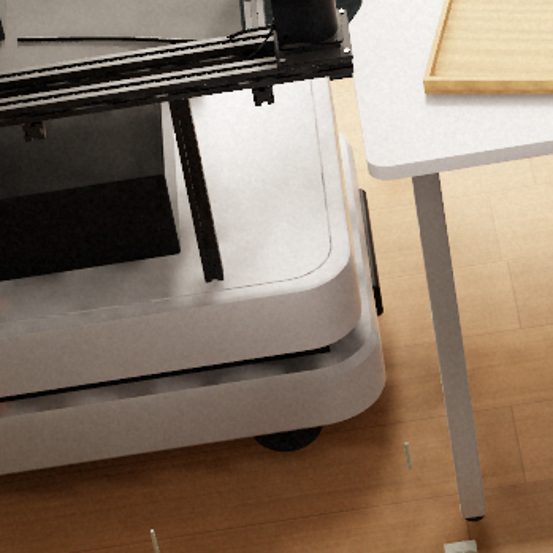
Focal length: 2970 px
Query: How far into the scene is pixel <453, 292>, counting from the camera?
Options: 437cm | 299cm
Result: 437cm
Query: Estimate, in the real 3D scene, the distance from pixel <287, 289> to pixel <433, 102>.
Options: 49cm | 27cm
Result: 49cm
Query: how far pixel <168, 545> from pixel <257, 536>
Options: 7cm | 30cm | 64cm | 14cm
Result: 14cm
Query: Quick one: depth of pixel <257, 536>?
Options: 2076cm | 471cm | 989cm | 4357cm
Result: 471cm
Query: Find the distance between pixel <287, 289> and the camera.
Options: 813cm | 462cm | 1432cm | 262cm
Result: 462cm
Query: Depth to pixel <433, 102>, please.
Options: 1909cm | 703cm | 426cm | 1158cm
Result: 426cm
Query: What's the range from the camera to pixel <168, 545>?
Options: 472cm | 272cm
Result: 472cm
Query: What is the distance between the camera and pixel <461, 43>?
Options: 296cm | 137cm | 202cm | 435cm
Result: 435cm
